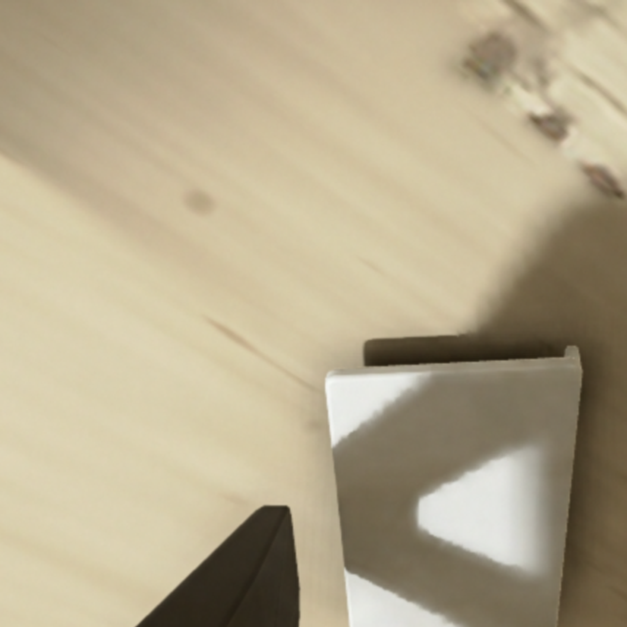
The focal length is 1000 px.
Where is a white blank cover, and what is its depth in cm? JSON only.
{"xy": [409, 456], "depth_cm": 10.2}
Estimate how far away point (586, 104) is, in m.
0.085
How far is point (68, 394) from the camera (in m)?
0.106
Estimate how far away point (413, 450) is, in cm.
10.2
